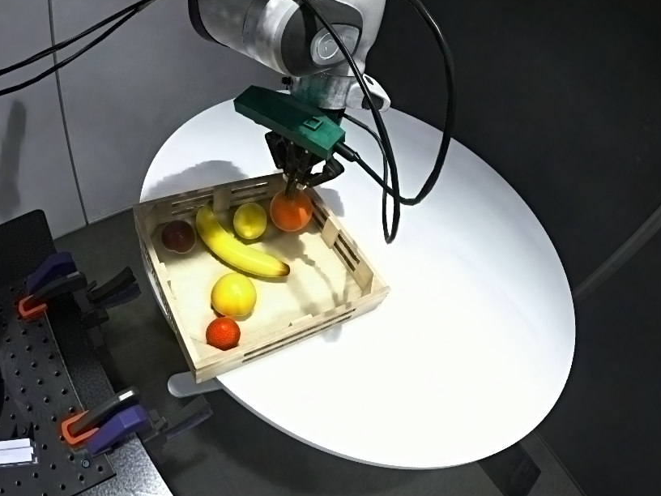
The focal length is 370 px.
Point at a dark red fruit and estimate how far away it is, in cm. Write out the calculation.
Pixel: (175, 237)
Edge pixels: (160, 236), (195, 236)
Apparent span = 195 - 160 = 35 px
Actual span ≈ 5.3 cm
Depth = focal length × actual span / apparent span = 370 × 5.3 / 35 = 56.0 cm
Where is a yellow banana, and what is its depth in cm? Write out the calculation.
Pixel: (255, 259)
Edge pixels: (197, 213), (272, 277)
Apparent span = √((272 - 197)² + (277 - 213)²) = 99 px
Actual span ≈ 15.3 cm
Depth = focal length × actual span / apparent span = 370 × 15.3 / 99 = 57.2 cm
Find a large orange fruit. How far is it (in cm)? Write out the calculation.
Pixel: (300, 214)
Edge pixels: (269, 209), (312, 211)
Apparent span = √((312 - 269)² + (211 - 209)²) = 43 px
Actual span ≈ 6.9 cm
Depth = focal length × actual span / apparent span = 370 × 6.9 / 43 = 59.4 cm
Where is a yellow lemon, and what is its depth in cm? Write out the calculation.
Pixel: (255, 215)
Edge pixels: (249, 202), (249, 239)
Apparent span = 239 - 202 = 37 px
Actual span ≈ 5.8 cm
Depth = focal length × actual span / apparent span = 370 × 5.8 / 37 = 58.0 cm
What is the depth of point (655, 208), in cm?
66.4
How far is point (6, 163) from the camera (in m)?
1.00
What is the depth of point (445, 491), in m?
1.09
